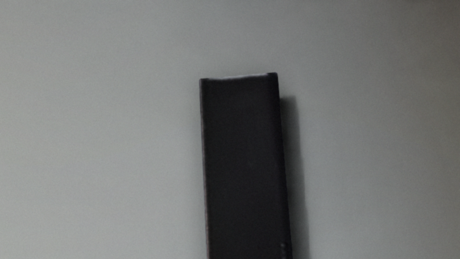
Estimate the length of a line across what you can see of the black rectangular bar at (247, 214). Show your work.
Real size ≈ 4.1 cm
Edge pixels: (204, 217), (289, 212)
Apparent size = √((289 − 204)² + (217 − 212)²) = 85 px
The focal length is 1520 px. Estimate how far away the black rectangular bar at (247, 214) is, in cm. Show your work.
Distance from the camera = focal length × real size ÷ apparent size = 1520 × 4.1 ÷ 85 = 73.3 cm
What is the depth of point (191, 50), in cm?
83.7
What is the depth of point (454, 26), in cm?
82.1
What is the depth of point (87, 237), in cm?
77.4
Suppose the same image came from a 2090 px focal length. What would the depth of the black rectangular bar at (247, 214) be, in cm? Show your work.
Distance from the camera = focal length × real size ÷ apparent size = 2090 × 4.1 ÷ 85 = 100.8 cm
